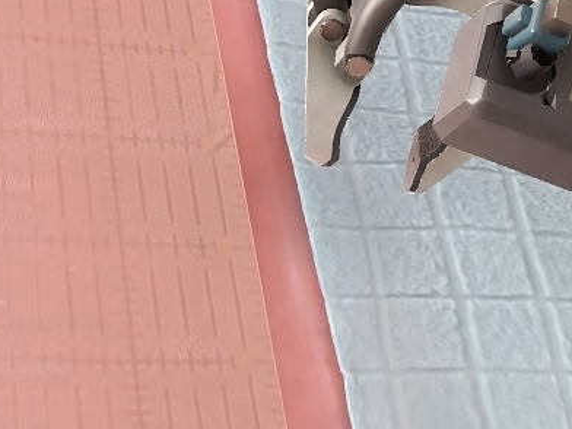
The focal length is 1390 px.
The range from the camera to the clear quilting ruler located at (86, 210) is five hundred five millimetres.
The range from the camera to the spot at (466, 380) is five hundred four millimetres.
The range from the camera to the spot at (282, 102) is five hundred sixty-seven millimetres.
